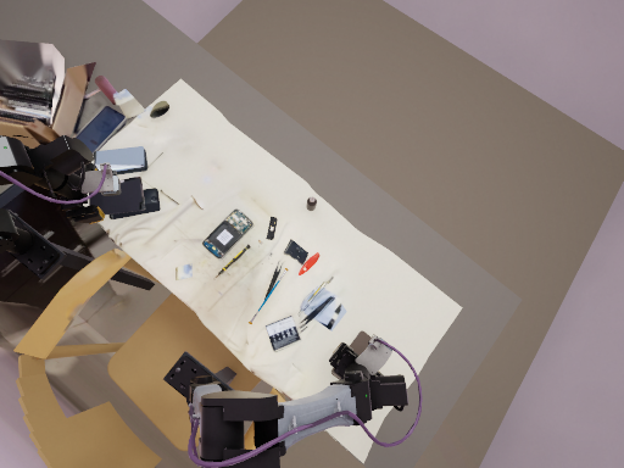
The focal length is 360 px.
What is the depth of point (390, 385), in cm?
68.5
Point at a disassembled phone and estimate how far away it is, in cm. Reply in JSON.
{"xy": [215, 246], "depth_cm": 96.1}
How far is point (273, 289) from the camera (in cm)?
94.1
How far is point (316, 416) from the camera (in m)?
0.546
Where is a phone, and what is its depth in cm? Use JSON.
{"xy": [102, 132], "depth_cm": 102.3}
